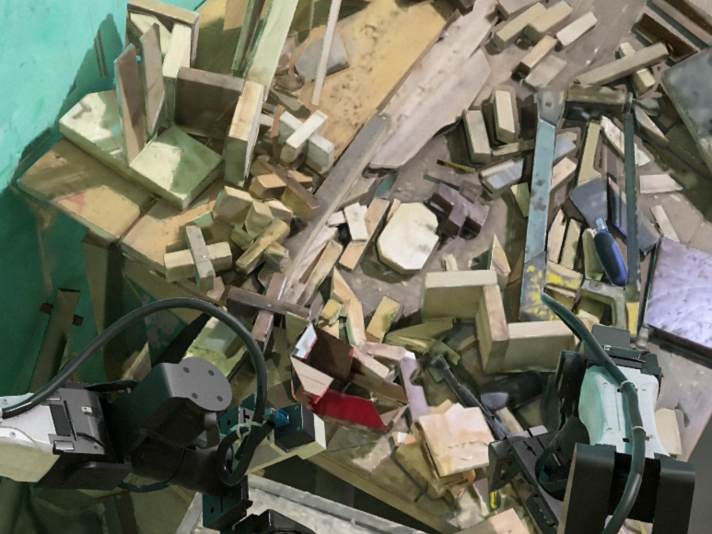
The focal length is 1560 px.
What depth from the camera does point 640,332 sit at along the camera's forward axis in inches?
73.56

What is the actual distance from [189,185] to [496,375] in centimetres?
43.9

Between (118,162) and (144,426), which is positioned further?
(118,162)

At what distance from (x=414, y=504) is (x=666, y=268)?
467 mm

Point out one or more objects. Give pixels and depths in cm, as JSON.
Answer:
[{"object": "wooden offcut", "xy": [504, 107], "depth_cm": 206.9}, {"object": "blue handled scraper", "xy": [596, 191], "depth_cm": 201.8}, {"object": "pale lavender square block", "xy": [704, 323], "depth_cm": 192.7}]

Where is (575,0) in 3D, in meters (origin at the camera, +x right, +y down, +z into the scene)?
(0.314, -0.382, 2.227)

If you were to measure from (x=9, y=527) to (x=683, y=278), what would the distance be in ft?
3.31

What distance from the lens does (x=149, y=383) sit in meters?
1.33

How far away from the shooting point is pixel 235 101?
1908mm

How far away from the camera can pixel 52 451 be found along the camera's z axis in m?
1.29

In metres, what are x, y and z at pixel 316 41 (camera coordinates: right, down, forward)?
(-0.053, -0.301, 2.075)

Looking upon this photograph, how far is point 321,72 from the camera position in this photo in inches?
78.46

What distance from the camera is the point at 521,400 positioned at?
1.84 meters

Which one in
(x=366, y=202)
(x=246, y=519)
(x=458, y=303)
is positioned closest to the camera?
(x=246, y=519)

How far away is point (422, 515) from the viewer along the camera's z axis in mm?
1773

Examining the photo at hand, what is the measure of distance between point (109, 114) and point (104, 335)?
65.3cm

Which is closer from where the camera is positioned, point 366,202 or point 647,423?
point 647,423

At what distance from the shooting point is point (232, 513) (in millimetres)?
1405
